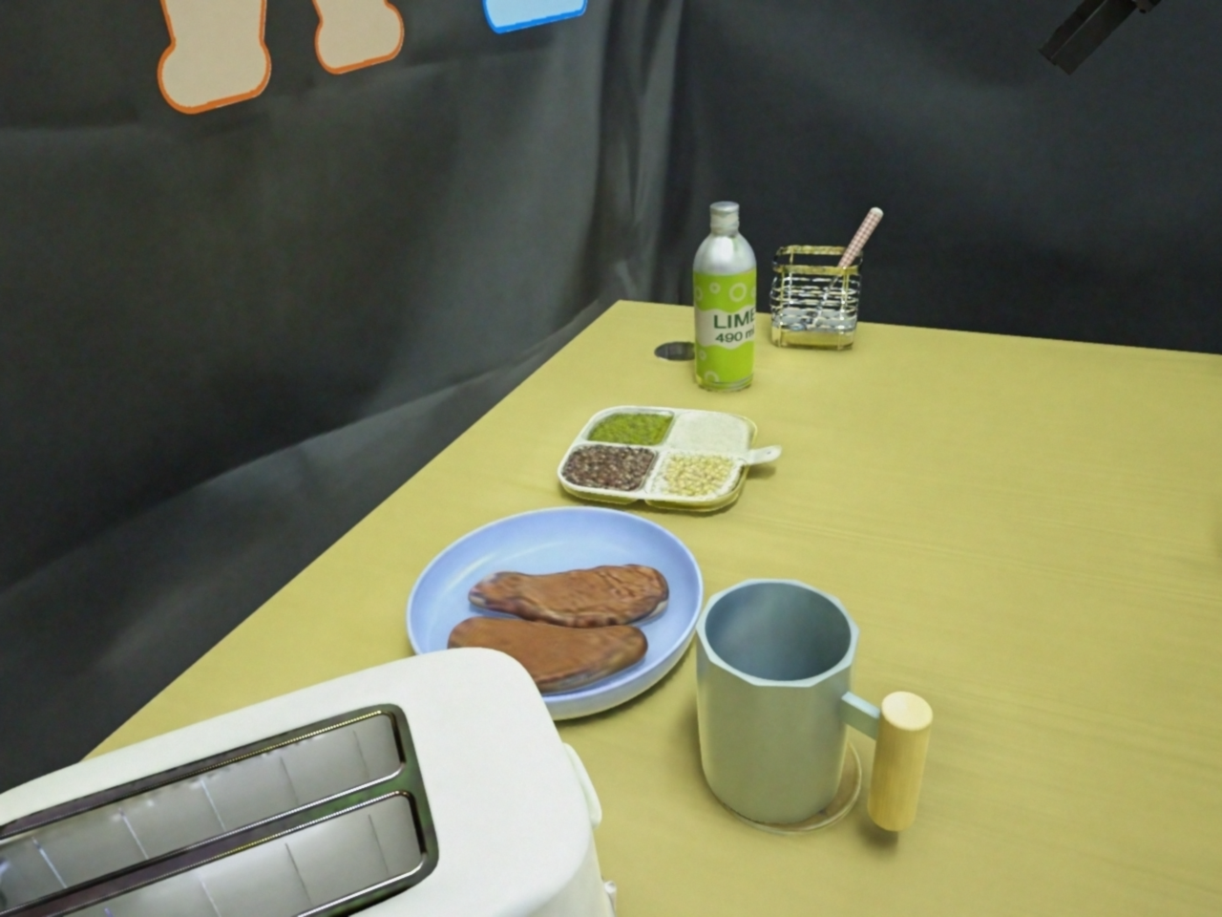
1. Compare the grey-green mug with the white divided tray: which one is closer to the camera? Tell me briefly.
The grey-green mug, it seems.
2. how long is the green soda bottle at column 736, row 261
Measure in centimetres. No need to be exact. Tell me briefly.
Estimated 17 cm.
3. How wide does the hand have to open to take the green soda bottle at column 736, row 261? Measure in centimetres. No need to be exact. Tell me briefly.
It's about 6 cm across.
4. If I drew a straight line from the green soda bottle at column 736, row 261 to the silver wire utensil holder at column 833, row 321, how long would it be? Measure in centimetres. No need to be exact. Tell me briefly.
My estimate is 25 cm.
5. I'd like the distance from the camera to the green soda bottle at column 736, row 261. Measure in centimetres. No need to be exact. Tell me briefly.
I'd estimate 85 cm.
